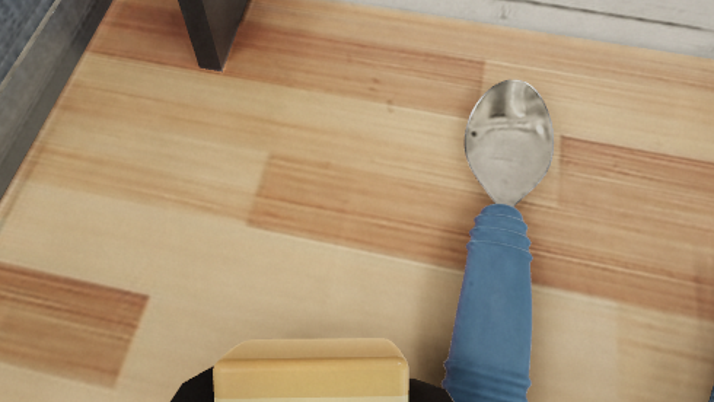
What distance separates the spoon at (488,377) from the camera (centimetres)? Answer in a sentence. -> From the lens, the spoon at (488,377) is about 14.0 cm away.
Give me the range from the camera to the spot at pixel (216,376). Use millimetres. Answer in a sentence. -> Measured from the camera, the spot at pixel (216,376) is 95 mm away.
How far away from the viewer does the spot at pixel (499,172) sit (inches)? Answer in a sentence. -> The spot at pixel (499,172) lies at roughly 7.2 in from the camera.
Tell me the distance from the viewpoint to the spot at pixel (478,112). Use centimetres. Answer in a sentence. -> In camera coordinates, the spot at pixel (478,112) has a depth of 18.9 cm.
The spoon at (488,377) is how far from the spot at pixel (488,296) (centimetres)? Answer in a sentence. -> The straight-line distance between the spot at pixel (488,296) and the spoon at (488,377) is 2.2 cm.
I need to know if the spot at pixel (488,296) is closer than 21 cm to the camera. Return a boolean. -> true
